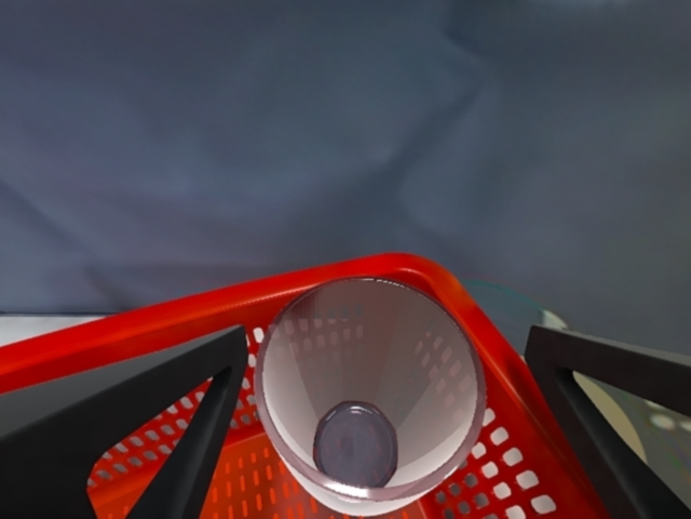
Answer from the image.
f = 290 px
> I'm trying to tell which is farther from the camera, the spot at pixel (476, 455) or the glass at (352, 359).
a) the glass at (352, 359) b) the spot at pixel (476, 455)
b)
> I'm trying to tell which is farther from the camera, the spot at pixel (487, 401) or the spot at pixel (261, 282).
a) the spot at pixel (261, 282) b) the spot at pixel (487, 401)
a)
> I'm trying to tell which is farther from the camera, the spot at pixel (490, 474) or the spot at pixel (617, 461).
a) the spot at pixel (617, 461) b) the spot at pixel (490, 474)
b)
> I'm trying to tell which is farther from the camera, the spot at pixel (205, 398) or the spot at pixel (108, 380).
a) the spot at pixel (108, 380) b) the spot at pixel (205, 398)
b)
